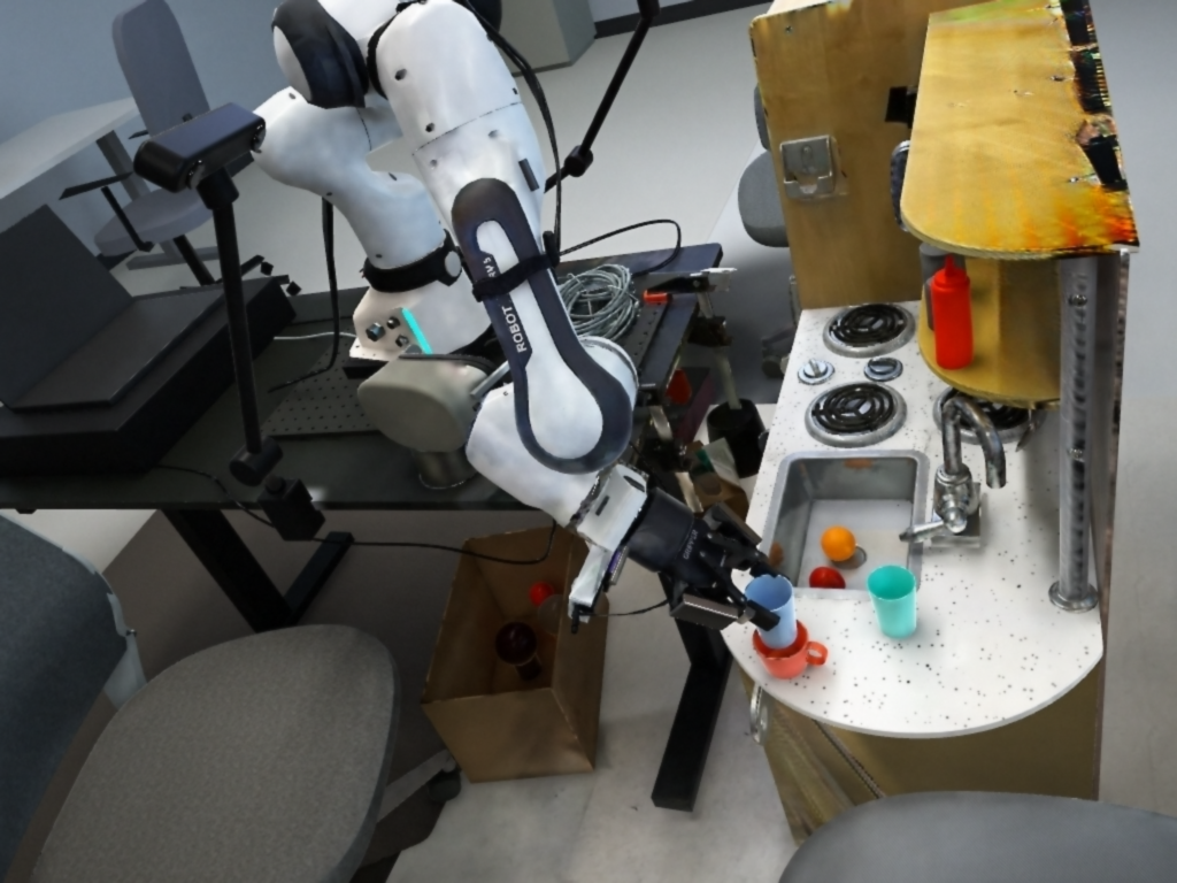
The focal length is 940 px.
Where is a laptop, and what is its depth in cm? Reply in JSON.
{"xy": [72, 316], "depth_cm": 168.9}
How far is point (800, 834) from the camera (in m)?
1.387
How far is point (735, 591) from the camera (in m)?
0.907
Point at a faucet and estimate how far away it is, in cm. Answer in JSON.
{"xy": [975, 414], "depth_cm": 92.8}
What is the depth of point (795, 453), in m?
1.252
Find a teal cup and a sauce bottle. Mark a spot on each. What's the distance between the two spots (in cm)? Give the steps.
Teal cup: at (893, 606), depth ≈ 94.4 cm
Sauce bottle: at (944, 301), depth ≈ 86.5 cm
Gap in the image plane ≈ 29.5 cm
Depth gap = 94.4 - 86.5 = 7.9 cm
Distance = √(gap in the image plane² + depth gap²) = √(29.5² + 7.9²) = 30.5 cm
